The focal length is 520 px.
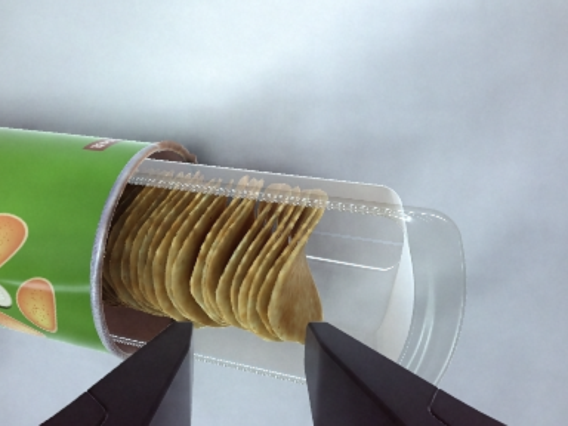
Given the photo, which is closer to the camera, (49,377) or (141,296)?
(141,296)

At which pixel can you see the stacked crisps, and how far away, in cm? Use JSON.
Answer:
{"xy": [225, 278], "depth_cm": 14.2}

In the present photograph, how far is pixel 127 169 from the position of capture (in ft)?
0.450

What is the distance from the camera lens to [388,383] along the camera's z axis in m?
0.075

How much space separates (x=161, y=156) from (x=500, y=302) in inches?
4.92

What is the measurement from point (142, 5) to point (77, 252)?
10.4 centimetres

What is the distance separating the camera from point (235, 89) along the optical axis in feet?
0.612

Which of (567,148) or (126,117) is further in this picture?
(126,117)

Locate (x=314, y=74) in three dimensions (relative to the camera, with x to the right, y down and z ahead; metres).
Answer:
(0.010, -0.047, 0.179)

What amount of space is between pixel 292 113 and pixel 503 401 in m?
0.126

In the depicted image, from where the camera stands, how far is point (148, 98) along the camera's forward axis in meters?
0.195

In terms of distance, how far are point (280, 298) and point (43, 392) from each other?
0.549 feet

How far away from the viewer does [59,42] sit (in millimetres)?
199

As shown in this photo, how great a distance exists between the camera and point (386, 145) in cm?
17.8

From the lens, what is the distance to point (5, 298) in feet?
0.459

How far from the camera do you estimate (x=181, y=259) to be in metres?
0.146

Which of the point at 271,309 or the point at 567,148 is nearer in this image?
the point at 271,309

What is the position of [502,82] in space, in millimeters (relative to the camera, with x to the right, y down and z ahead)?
(67, -40, 166)
